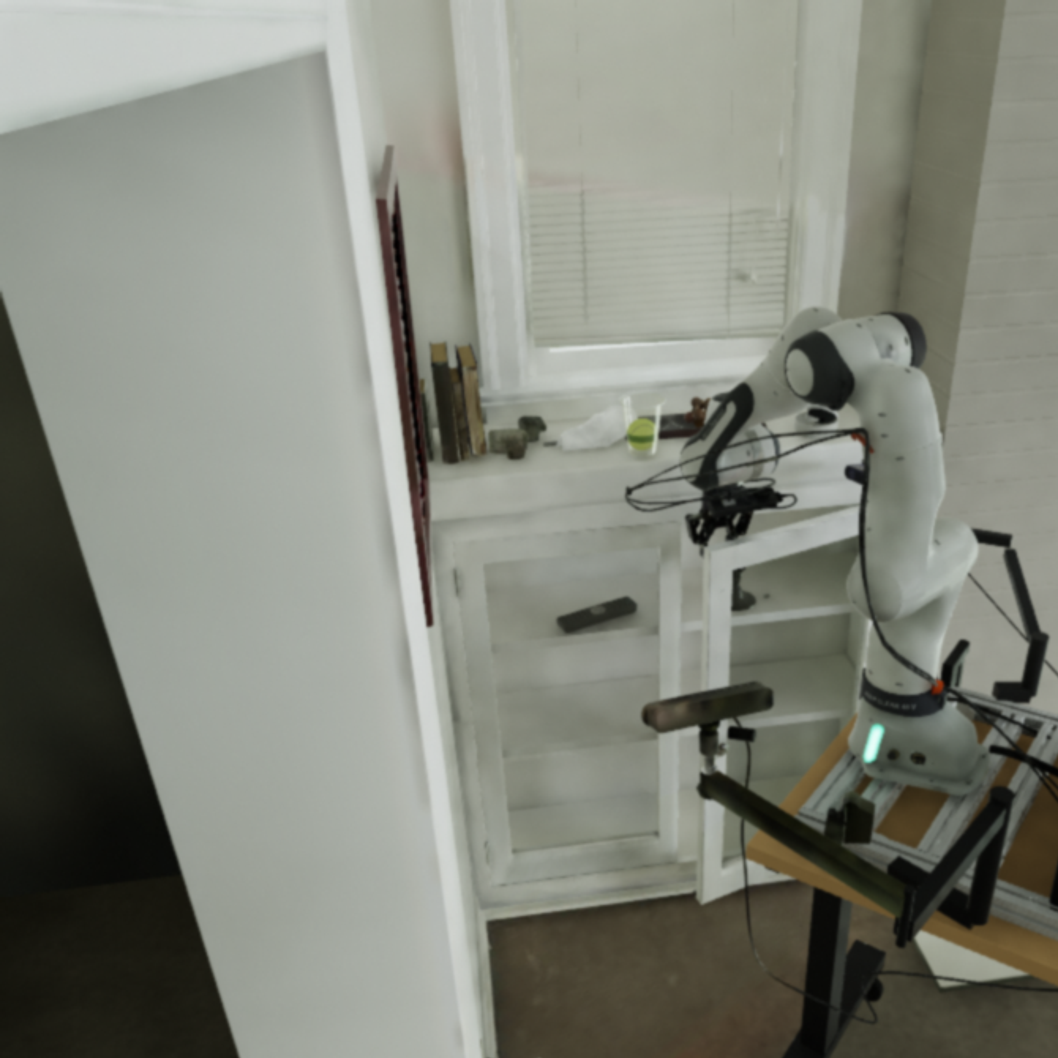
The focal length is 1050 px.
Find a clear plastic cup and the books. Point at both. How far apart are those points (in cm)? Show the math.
Clear plastic cup: at (648, 420), depth ≈ 209.8 cm
Books: at (441, 389), depth ≈ 206.2 cm
Gap across the image ≈ 41.3 cm
Depth gap = 209.8 - 206.2 = 3.6 cm
Straight-line distance = √(gap across the image² + depth gap²) = √(41.3² + 3.6²) = 41.5 cm
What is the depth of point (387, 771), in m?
1.040
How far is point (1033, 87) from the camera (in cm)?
187.4
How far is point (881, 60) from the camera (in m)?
2.097
